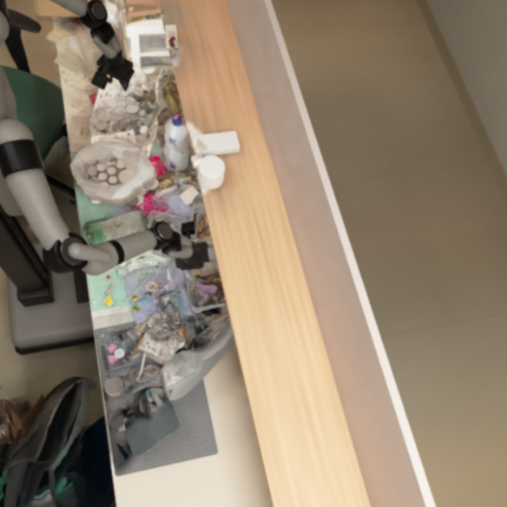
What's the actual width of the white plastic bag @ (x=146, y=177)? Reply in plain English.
For the white plastic bag @ (x=146, y=177), the width is 24 cm.
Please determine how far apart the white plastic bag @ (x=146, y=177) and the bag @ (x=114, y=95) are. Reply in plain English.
The bag @ (x=114, y=95) lies at a distance from the white plastic bag @ (x=146, y=177) of about 42 cm.
